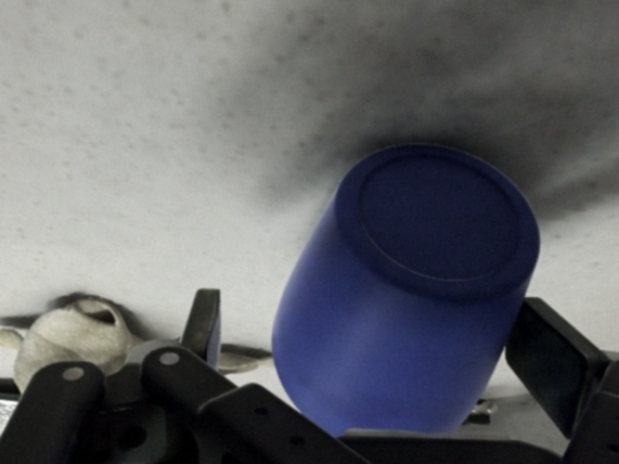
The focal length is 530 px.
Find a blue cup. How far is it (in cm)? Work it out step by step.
Location: (378, 334)
Endpoints: (304, 246), (505, 346)
Apparent size = √((505 - 304)² + (346 - 246)²) = 225 px
Physical size ≈ 5.9 cm
Depth = focal length × physical size / apparent size = 530 × 5.9 / 225 = 13.9 cm
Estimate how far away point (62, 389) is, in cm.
10.1
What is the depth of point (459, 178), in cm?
14.3
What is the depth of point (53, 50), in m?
0.123
